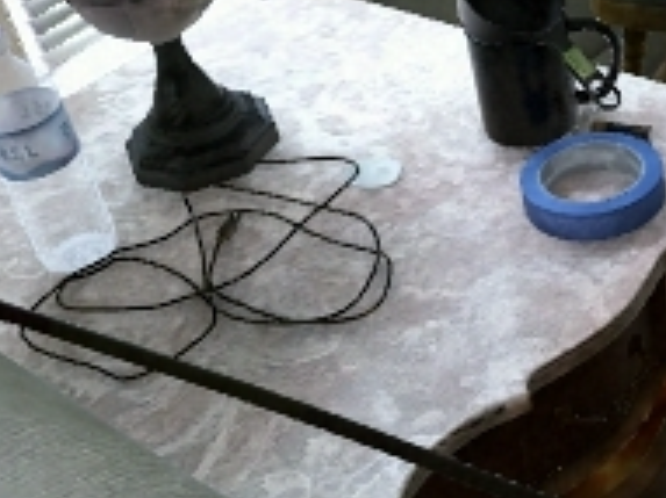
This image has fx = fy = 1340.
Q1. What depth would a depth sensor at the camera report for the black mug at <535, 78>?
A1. Close to 1.05m.

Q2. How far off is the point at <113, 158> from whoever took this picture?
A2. I'd say 1.22m.

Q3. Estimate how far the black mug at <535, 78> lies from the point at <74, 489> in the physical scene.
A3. My estimate is 0.52m.

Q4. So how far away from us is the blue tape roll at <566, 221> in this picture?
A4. 0.96m.

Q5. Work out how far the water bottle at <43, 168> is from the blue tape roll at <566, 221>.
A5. 0.39m or so.

